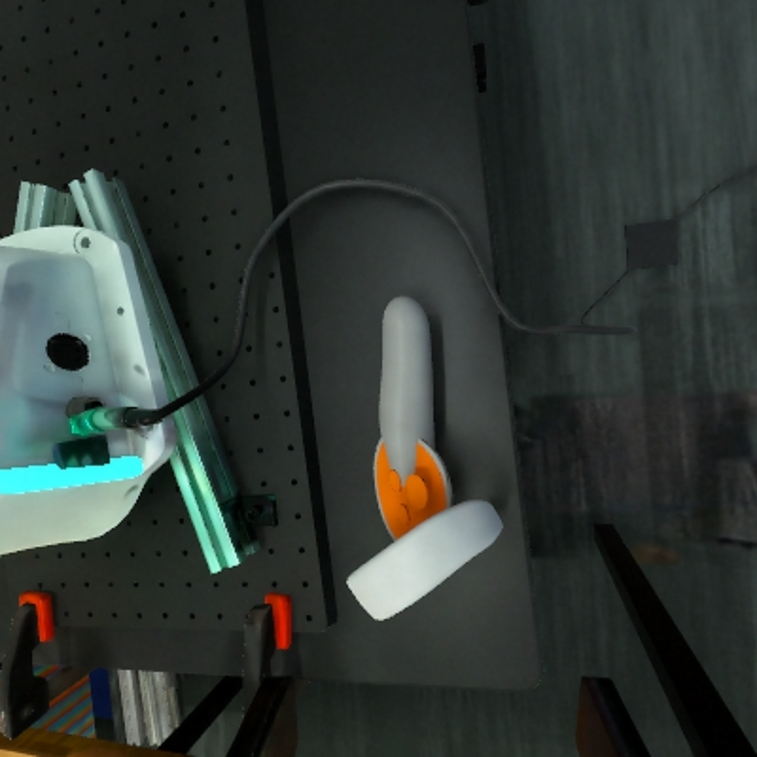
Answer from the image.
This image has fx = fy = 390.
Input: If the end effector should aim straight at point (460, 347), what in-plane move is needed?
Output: Roughly 0.8 inches to the right and 2.8 inches up.
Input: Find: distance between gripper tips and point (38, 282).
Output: Close to 11.7 inches.
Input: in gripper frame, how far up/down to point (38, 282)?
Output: For the arm to point straight at point (38, 282), its up/down shift in the tool frame is 4.4 inches up.
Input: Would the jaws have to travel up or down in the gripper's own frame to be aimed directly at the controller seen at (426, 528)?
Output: In the end effector's frame, pointing straight at the controller seen at (426, 528) requires the gripper to move down.
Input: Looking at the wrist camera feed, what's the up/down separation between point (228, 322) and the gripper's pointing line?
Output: Shift 3.4 inches up to line up.
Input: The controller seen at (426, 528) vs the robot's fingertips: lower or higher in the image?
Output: The controller seen at (426, 528) is higher in the image.
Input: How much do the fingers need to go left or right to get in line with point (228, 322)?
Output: Around 6.0 inches to the left.
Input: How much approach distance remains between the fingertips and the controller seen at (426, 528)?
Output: The controller is 3.6 inches ahead.
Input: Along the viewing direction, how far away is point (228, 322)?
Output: It's about 11.7 inches away.
